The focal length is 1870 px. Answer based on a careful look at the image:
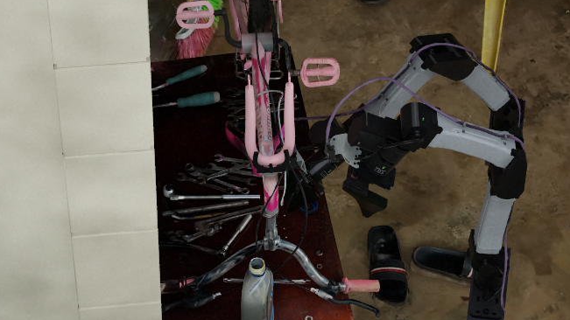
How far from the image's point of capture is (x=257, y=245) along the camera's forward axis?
4.030m

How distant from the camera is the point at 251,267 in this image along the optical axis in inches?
153.38

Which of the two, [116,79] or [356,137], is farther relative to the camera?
[356,137]

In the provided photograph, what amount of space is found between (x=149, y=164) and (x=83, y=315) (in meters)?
0.405

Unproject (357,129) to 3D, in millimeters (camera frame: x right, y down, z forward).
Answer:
(145, -60, 3728)

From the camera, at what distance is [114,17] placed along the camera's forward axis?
2.708 meters

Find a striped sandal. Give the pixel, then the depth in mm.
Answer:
(381, 250), 5167 mm

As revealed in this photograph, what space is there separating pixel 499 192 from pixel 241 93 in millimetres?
910

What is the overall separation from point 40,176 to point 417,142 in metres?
0.990

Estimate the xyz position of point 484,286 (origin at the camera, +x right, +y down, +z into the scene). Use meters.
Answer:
(0.438, 0.278, 4.101)

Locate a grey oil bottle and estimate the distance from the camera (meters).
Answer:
(261,299), 3.926 meters

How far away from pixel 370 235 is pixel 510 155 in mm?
1461

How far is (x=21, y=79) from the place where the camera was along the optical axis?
2.787m

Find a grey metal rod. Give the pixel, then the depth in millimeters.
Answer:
(201,209), 4276 millimeters

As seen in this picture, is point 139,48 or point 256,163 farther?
point 256,163

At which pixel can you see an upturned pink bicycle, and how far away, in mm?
(256, 13), 4179 mm

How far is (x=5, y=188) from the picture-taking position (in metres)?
2.970

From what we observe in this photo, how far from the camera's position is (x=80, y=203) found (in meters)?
3.014

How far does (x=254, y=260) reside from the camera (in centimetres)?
391.5

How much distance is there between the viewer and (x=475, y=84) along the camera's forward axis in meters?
4.204
